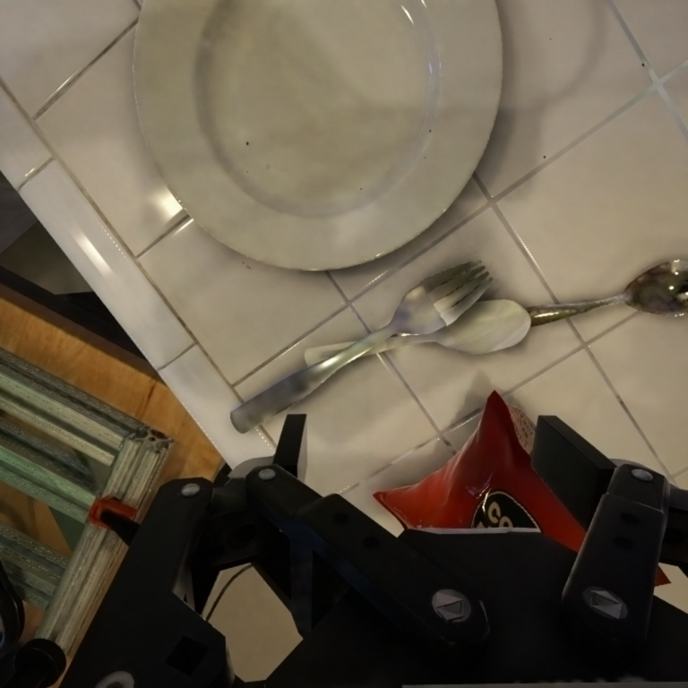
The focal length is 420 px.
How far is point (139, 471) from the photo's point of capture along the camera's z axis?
1.384 ft

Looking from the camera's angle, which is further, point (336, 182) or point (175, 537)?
point (336, 182)

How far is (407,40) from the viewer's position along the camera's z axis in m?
0.246

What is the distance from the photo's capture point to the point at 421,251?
27.6 cm

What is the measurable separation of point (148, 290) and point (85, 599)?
37.8 cm

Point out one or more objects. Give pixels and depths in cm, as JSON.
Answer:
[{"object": "pale spoon", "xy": [474, 330], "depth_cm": 27.6}, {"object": "metal fork", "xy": [412, 314], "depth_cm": 27.8}, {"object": "metal teaspoon", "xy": [667, 285], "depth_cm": 26.2}]

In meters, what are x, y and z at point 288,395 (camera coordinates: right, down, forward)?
(-0.039, 0.036, 0.291)

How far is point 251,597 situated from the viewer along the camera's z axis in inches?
55.45

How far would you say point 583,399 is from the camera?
28.3 centimetres

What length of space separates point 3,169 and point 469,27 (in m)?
0.314

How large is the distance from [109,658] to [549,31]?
0.333m

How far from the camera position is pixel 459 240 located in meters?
0.272

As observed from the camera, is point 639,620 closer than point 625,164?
Yes

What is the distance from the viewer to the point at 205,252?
0.945 feet

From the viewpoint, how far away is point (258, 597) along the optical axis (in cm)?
140.6

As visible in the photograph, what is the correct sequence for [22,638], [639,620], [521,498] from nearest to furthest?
[639,620]
[521,498]
[22,638]

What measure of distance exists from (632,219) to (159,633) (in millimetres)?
310

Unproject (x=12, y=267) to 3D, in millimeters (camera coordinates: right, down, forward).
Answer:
(-1001, -232, 1273)
